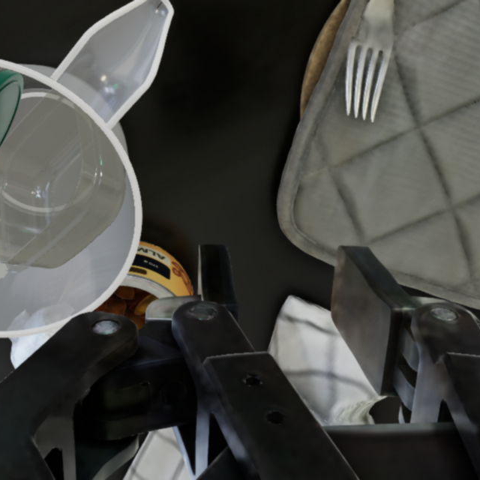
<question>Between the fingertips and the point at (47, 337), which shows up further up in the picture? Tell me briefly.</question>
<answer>The fingertips are further up in the picture.</answer>
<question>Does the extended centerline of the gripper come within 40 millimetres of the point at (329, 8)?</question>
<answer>Nope.</answer>
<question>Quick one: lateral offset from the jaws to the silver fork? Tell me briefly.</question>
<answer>About 86 millimetres to the right, I think.</answer>
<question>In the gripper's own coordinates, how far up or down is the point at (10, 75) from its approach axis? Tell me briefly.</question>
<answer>Shift 32 millimetres up.</answer>
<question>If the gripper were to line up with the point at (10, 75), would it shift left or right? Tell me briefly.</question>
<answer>Easy: left.</answer>
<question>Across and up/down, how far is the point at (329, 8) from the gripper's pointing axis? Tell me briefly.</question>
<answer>You'd move 64 millimetres to the right and 62 millimetres up.</answer>
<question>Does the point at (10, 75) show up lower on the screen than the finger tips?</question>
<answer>Nope.</answer>
